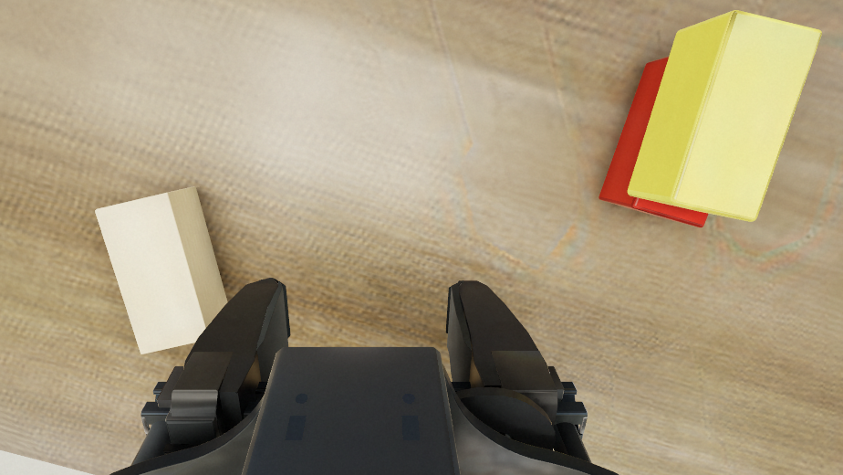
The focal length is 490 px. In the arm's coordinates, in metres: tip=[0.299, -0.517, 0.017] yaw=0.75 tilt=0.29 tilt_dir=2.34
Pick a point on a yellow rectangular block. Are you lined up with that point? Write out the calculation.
Yellow rectangular block: at (739, 109)
Spot straight below the gripper: (372, 260)
Error right in the image ≈ 0.115 m
Error up in the image ≈ 0.063 m
Image right, in the arm's axes = (cos(yaw), sin(yaw)) = (cos(0.75), sin(0.75)) = (0.732, 0.682)
Image up, in the arm's axes = (-sin(yaw), cos(yaw)) = (-0.682, 0.732)
Move = error right · image right + error up · image up = 0.115 · (0.732, 0.682) + 0.063 · (-0.682, 0.732) = (0.041, 0.125) m
Goal = tip + move = (0.299, -0.517) + (0.041, 0.125) = (0.340, -0.392) m
Length of the move = √(0.041² + 0.125²) = 0.132 m
Lined up (within 0.02 m)? 0.132 ≥ 0.02, so no
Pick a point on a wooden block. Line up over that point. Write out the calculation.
Wooden block: at (146, 248)
Spot straight below the gripper: (372, 260)
Error right in the image ≈ -0.087 m
Error up in the image ≈ 0.011 m
Image right, in the arm's axes = (cos(yaw), sin(yaw)) = (cos(0.75), sin(0.75)) = (0.732, 0.682)
Image up, in the arm's axes = (-sin(yaw), cos(yaw)) = (-0.682, 0.732)
Move = error right · image right + error up · image up = -0.087 · (0.732, 0.682) + 0.011 · (-0.682, 0.732) = (-0.071, -0.051) m
Goal = tip + move = (0.299, -0.517) + (-0.071, -0.051) = (0.228, -0.568) m
Length of the move = √((-0.071)² + (-0.051)²) = 0.087 m
Already lined up (within 0.02 m)? 0.087 ≥ 0.02, so no
